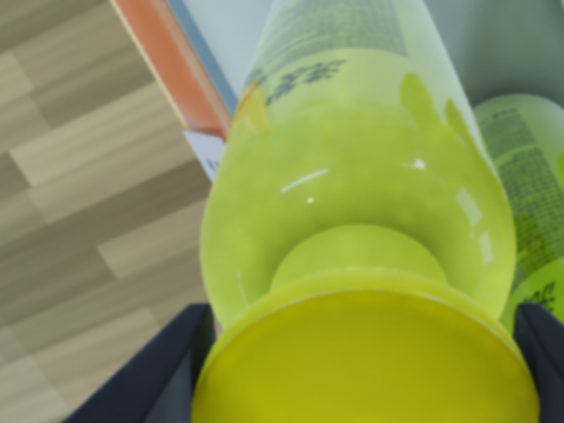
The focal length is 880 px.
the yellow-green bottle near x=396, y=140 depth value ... 12 cm
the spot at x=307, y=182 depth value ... 12 cm
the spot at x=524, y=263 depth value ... 21 cm
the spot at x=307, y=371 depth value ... 10 cm
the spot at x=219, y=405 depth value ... 10 cm
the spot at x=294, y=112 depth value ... 13 cm
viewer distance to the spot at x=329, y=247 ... 12 cm
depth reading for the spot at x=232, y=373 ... 10 cm
